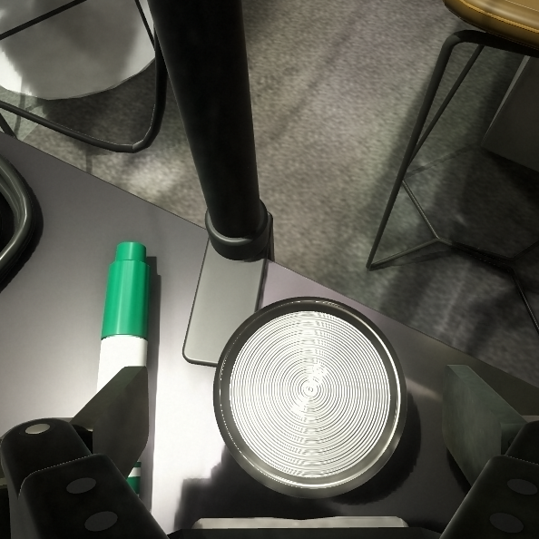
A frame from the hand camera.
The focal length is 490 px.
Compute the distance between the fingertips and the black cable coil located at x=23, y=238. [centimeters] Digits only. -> 15.6
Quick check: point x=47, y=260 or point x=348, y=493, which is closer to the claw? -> point x=348, y=493
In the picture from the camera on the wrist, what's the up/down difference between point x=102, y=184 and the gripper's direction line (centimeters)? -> up 6.5
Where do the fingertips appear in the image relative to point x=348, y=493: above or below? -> above
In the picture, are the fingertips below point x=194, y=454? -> no
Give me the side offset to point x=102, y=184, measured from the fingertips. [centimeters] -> left 9.6
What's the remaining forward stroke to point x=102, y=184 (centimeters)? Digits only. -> 11.0
